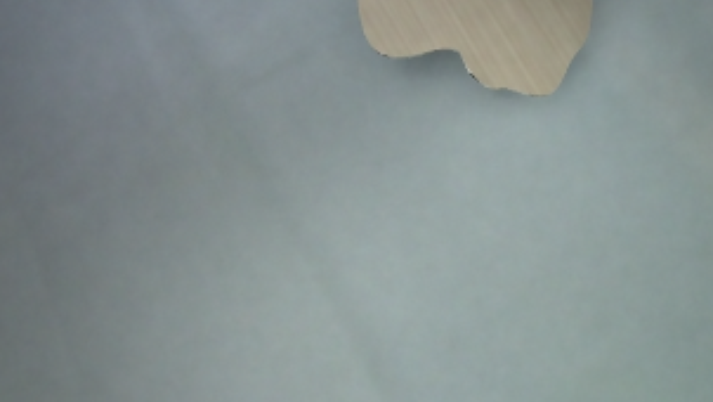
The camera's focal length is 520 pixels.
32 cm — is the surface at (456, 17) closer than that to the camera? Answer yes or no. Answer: Yes
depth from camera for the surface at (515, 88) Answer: Approx. 13.8 cm
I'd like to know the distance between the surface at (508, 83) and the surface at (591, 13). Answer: Approx. 3.1 cm
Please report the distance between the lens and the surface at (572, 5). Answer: Approx. 13.3 cm
